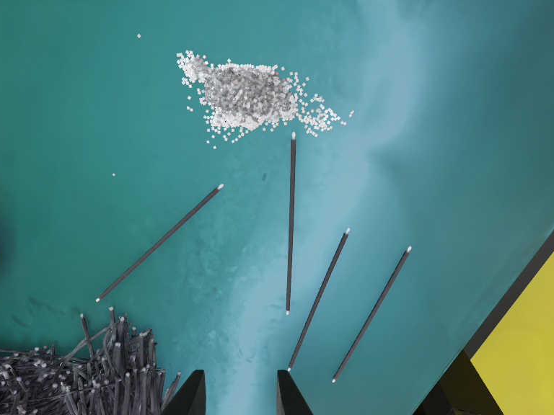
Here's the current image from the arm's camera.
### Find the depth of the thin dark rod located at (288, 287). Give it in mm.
approximately 186 millimeters

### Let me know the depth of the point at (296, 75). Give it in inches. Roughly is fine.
approximately 6 inches

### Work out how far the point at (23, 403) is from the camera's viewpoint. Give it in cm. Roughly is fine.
approximately 19 centimeters

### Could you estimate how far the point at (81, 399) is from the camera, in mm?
approximately 200 millimeters

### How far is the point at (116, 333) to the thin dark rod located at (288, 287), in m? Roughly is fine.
approximately 0.10 meters

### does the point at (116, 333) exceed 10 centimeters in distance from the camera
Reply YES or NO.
YES

